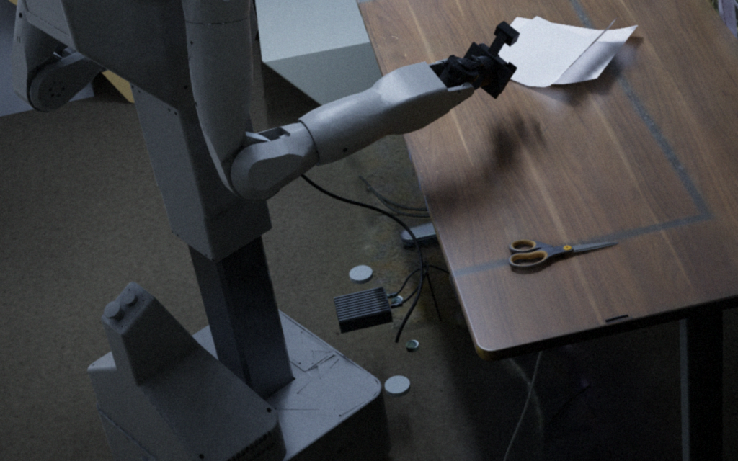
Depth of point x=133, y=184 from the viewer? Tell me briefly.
The camera's distance to point x=133, y=184 comes out to 478 cm.
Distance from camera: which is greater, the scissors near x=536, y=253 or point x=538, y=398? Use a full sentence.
For the scissors near x=536, y=253 versus point x=538, y=398, the deeper object is point x=538, y=398.
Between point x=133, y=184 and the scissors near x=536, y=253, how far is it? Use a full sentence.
The 3D distance between the scissors near x=536, y=253 and point x=133, y=184 comes to 216 cm.
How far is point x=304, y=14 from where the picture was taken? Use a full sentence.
Relative to the camera, point x=304, y=14 sits at a depth of 486 cm.
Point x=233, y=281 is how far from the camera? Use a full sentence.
Seen from the camera, point x=233, y=281 lies at a depth of 338 cm.
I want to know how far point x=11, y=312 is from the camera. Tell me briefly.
Point x=11, y=312 lies at roughly 437 cm from the camera.
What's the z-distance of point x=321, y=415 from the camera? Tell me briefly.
The camera sees point x=321, y=415 at a depth of 353 cm.
